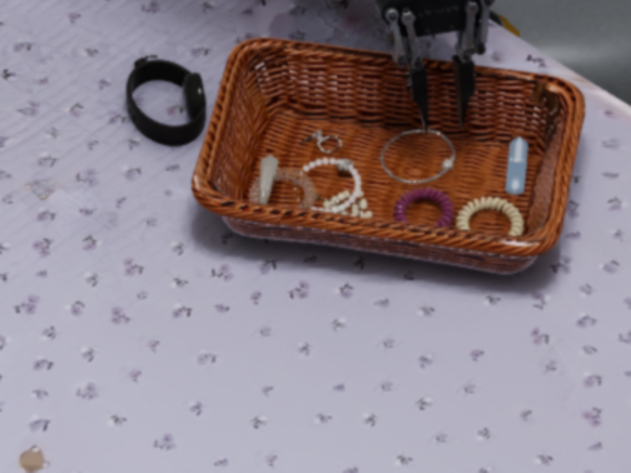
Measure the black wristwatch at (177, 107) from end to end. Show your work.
Actual span ~ 7.2 cm
Edge pixels: (126, 85), (206, 120)
Span in the image = sqrt((206 - 126)**2 + (120 - 85)**2) = 87 px
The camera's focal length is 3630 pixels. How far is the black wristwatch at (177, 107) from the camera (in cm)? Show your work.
Depth = focal length * actual span / span in the image = 3630 * 7.2 / 87 = 300.4 cm
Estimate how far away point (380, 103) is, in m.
3.00
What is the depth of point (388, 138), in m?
2.99
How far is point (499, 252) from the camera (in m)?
2.85
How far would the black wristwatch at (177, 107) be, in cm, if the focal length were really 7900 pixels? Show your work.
Depth = focal length * actual span / span in the image = 7900 * 7.2 / 87 = 653.8 cm
